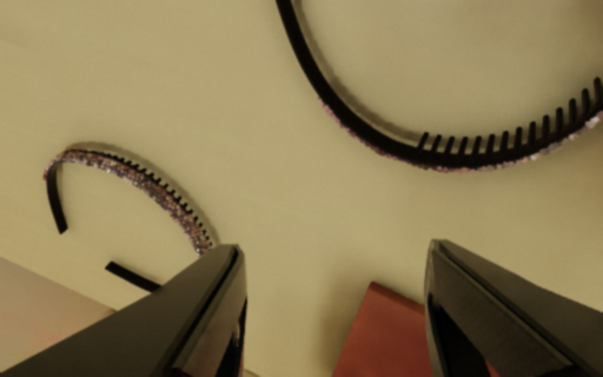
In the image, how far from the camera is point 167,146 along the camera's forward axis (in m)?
0.316

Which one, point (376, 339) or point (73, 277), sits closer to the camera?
point (376, 339)

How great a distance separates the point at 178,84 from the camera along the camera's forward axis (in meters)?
0.280

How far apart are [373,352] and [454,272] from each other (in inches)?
10.19

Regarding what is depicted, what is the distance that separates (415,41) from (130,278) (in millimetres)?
297

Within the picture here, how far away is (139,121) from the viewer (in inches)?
12.34

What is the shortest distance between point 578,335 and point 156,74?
0.824 feet

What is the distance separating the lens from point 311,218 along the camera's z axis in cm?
29.9

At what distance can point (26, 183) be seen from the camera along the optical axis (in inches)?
16.53

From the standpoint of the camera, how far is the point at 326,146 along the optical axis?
26.2 cm

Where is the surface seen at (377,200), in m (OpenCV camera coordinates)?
(0.036, 0.006, 0.270)

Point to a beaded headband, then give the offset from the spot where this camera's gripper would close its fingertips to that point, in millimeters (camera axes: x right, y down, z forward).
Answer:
(92, 156), offset (-129, -37, 214)

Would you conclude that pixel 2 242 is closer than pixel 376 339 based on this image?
No

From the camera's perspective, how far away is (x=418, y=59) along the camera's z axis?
0.213 m

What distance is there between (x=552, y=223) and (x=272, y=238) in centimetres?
15.1

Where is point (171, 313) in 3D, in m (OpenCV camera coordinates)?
(-0.017, 0.016, 0.075)

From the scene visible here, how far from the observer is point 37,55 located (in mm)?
317

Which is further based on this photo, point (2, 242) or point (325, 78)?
point (2, 242)
